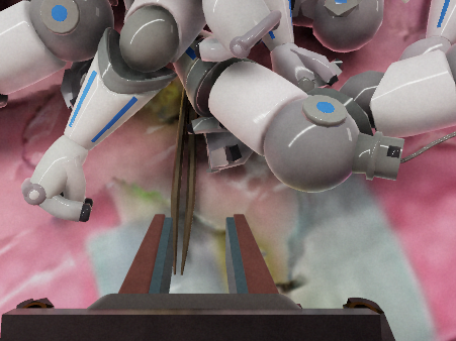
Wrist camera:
<question>Which is nearer the gripper: the surface at (435, 75), or the tweezers at (174, 206)?</question>
<answer>tweezers at (174, 206)</answer>
<question>Please tell me if, in the camera image, the end effector must shift up or down to be aimed at the surface at (363, 58).</question>
<answer>up</answer>
<question>If the gripper were to line up with the surface at (363, 58), would it shift left or right?</question>
<answer>right</answer>
